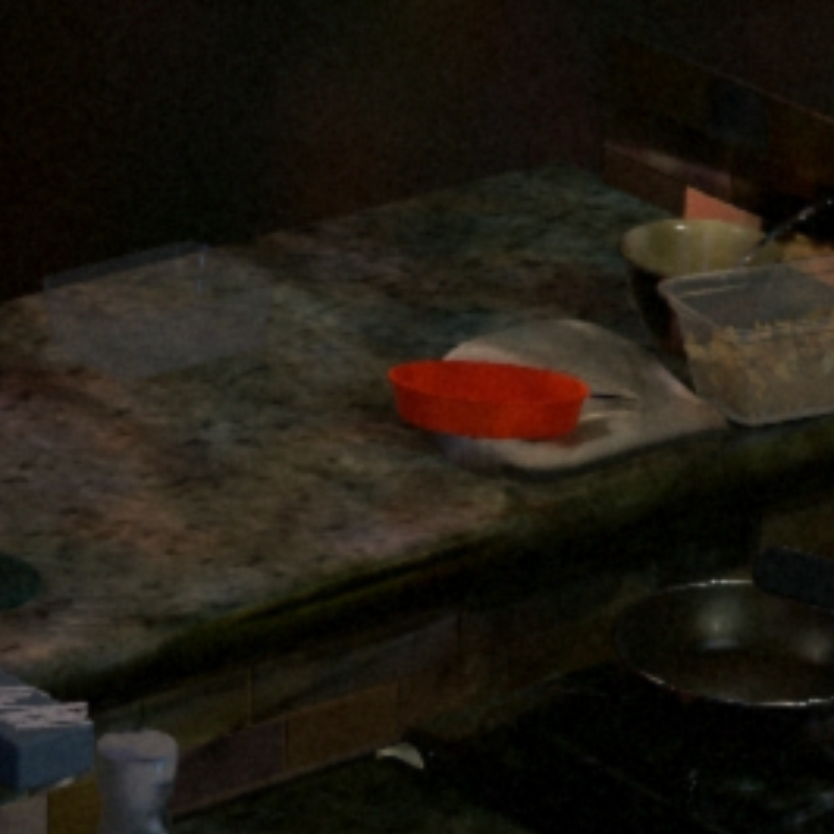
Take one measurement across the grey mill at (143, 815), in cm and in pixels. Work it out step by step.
True size ≈ 4.3 cm
Endpoints: (101, 814), (169, 816)
Size in pixels = √((169 - 101)² + (816 - 814)²) = 68 px
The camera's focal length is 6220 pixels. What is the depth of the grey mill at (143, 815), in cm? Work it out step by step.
Distance from the camera = focal length · true size / size in pixels = 6220 · 4.3 / 68 = 393.3 cm
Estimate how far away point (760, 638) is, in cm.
441.2
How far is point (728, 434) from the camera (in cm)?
449.9
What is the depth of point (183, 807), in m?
4.257
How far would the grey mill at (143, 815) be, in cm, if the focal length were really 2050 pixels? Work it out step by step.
Distance from the camera = focal length · true size / size in pixels = 2050 · 4.3 / 68 = 129.6 cm
